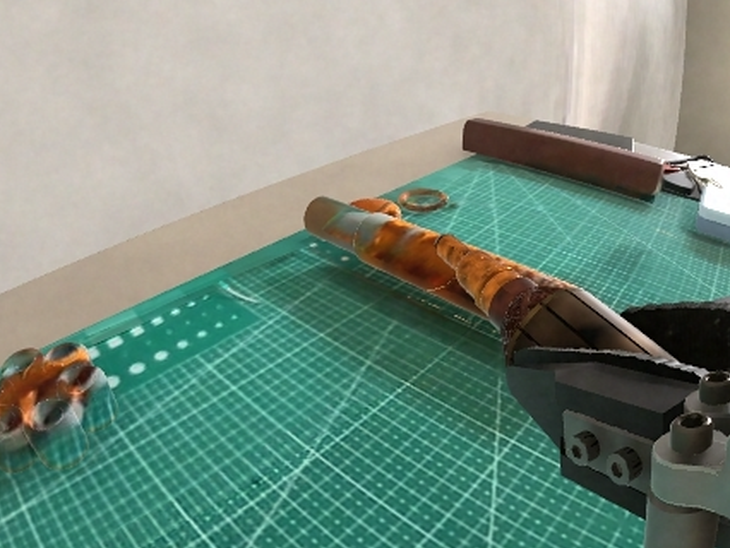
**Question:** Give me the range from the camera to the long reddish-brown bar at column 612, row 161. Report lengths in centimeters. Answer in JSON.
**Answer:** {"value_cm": 36.7}

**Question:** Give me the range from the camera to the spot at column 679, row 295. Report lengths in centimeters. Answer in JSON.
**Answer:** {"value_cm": 24.2}

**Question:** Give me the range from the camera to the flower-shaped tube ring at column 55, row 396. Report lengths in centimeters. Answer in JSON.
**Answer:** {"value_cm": 16.6}

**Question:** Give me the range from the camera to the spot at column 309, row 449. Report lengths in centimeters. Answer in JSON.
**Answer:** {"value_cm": 17.1}

